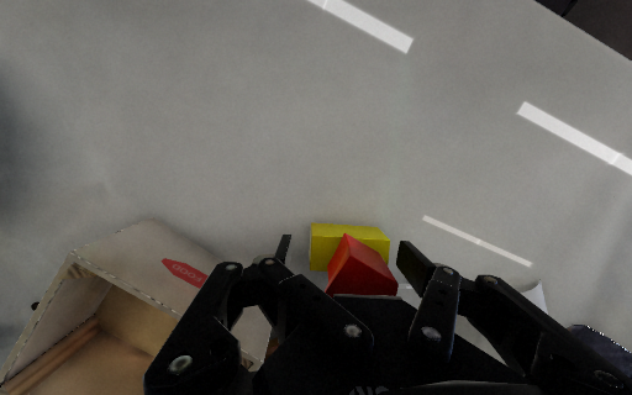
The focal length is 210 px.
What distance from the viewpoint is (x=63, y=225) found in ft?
0.576

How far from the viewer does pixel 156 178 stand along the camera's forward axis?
0.551 feet

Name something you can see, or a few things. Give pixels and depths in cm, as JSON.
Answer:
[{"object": "yellow block", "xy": [326, 246], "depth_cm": 15.2}]

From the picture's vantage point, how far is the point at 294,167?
16.8cm

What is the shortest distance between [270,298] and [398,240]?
12.5 cm

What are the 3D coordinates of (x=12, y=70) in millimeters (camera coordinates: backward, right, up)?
(-149, -219, 92)

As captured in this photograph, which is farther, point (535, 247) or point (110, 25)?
point (535, 247)

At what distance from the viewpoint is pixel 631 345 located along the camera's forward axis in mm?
217

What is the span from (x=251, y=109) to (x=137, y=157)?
0.326 feet

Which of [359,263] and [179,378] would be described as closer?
[179,378]

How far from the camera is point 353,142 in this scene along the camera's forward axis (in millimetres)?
165

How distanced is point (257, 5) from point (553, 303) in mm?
369

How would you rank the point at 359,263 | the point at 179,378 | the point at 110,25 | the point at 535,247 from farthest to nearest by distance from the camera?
the point at 535,247 → the point at 110,25 → the point at 359,263 → the point at 179,378

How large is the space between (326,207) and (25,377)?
9.58 inches

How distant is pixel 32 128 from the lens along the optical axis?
0.158 m

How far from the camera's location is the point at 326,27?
0.146m

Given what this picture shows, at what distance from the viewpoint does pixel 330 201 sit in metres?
0.175

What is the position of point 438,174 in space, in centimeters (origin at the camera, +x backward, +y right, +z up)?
(-17.2, 10.3, 1.9)
